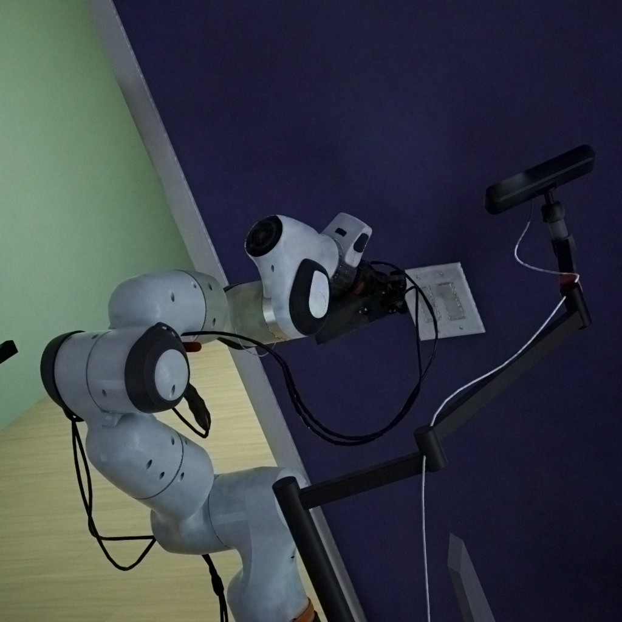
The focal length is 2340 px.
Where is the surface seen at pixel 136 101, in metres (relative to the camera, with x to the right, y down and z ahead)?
(-0.297, -0.356, 3.972)

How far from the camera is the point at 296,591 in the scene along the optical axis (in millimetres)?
3362

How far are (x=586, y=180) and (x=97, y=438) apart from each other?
2.906 feet

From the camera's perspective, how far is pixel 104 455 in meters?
3.130

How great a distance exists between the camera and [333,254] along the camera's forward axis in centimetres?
349.4

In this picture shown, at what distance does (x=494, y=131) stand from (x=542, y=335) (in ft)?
2.172

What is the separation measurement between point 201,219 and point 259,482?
83.5cm

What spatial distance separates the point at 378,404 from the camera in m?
3.980

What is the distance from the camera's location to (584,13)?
133.84 inches

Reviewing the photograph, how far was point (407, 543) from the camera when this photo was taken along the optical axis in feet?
13.432

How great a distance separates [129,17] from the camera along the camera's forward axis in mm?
3893

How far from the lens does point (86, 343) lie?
3.132m

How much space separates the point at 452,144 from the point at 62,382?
82.2 centimetres

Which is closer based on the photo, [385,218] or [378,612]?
[385,218]

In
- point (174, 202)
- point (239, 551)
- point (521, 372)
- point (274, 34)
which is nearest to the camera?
point (521, 372)

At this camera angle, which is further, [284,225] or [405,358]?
[405,358]

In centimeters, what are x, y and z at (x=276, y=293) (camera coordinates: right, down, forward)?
(-5.0, -2.5, 341.7)
